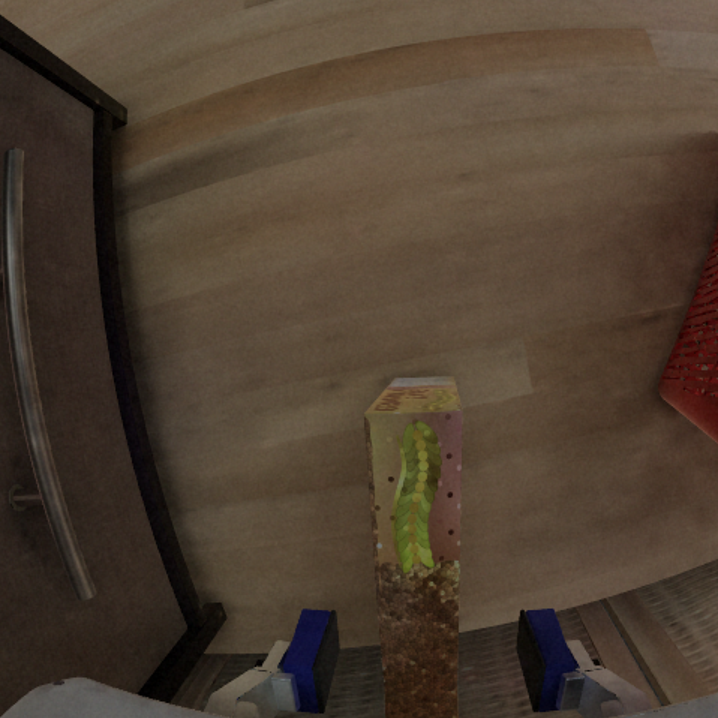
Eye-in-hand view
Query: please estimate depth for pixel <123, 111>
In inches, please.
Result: In this image, the depth of pixel <123, 111> is roughly 12 inches.
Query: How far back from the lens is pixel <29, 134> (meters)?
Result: The camera is separated from pixel <29, 134> by 0.20 meters.
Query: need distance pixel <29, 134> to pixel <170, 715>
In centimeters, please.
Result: The segment joining pixel <29, 134> and pixel <170, 715> has a length of 27 centimeters.
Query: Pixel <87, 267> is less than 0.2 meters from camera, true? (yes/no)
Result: no
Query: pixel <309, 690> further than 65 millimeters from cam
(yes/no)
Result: yes
